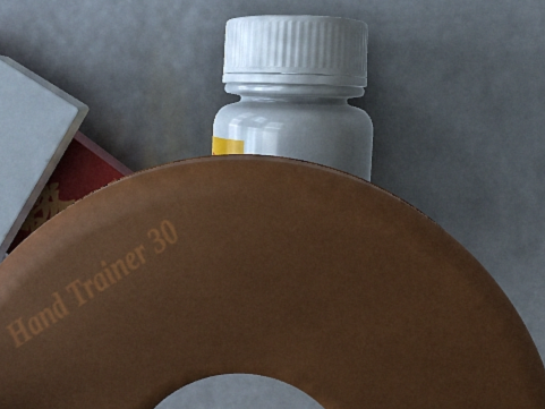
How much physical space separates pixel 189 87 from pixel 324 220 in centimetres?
9.1

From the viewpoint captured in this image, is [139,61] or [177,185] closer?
[177,185]

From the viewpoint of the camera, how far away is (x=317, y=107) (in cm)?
13.1

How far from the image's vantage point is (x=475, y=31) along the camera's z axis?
160 millimetres

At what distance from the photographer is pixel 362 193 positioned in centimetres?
8.2

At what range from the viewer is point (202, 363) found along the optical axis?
8.2 cm

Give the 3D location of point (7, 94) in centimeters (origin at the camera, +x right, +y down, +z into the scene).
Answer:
(-5.9, -2.5, 13.9)

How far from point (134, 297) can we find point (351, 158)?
66 mm

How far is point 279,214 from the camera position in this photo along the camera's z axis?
0.263ft

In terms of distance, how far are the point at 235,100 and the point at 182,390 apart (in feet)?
0.26

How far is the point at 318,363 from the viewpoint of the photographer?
8.3 cm

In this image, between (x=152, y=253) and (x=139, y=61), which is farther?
(x=139, y=61)

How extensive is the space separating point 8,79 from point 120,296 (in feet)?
0.26

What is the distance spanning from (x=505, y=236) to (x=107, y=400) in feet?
0.40

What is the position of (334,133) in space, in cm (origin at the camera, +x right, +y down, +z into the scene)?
(1.3, -1.5, 12.9)

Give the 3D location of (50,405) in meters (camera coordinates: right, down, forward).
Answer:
(-0.029, 0.026, 0.082)

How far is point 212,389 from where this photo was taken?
0.576 feet

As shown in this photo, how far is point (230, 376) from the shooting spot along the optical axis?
17.5cm

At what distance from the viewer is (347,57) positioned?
0.13m

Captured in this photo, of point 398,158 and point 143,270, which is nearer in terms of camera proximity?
point 143,270

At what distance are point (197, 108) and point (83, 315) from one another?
0.09 metres
